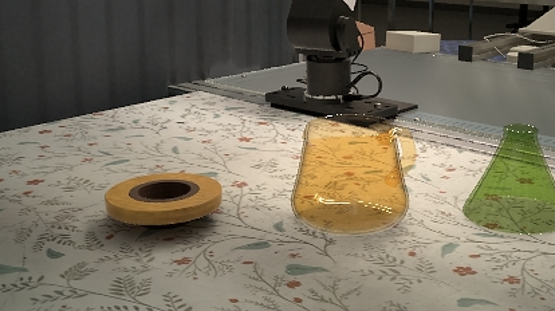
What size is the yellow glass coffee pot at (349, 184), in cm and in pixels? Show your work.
Actual size: about 9.1 cm
Edges: (299, 167), (404, 183)
Size in pixels = sqrt((404 - 299)^2 + (183 - 167)^2) = 106 px
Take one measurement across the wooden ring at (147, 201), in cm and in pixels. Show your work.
Actual size: about 9.8 cm
Edges: (104, 201), (222, 201)
Size in pixels = 222 - 104 = 118 px
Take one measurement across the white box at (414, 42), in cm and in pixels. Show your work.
Actual size: about 11.0 cm
Edges: (386, 42), (439, 42)
Size in pixels = 439 - 386 = 53 px
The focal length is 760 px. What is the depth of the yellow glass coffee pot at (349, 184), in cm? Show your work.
Distance = focal length * actual size / size in pixels = 760 * 9.1 / 106 = 65.2 cm
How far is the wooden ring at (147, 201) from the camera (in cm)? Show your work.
Distance = focal length * actual size / size in pixels = 760 * 9.8 / 118 = 63.1 cm
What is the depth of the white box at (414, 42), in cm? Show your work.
Distance = focal length * actual size / size in pixels = 760 * 11.0 / 53 = 157.7 cm
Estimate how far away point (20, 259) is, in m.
0.597
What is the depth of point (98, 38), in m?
1.137
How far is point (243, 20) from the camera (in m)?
1.354
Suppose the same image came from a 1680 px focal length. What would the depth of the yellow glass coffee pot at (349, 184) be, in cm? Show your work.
Distance = focal length * actual size / size in pixels = 1680 * 9.1 / 106 = 144.2 cm
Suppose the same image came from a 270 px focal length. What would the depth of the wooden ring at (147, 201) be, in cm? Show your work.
Distance = focal length * actual size / size in pixels = 270 * 9.8 / 118 = 22.4 cm
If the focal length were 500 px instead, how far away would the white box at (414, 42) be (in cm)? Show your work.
Distance = focal length * actual size / size in pixels = 500 * 11.0 / 53 = 103.8 cm
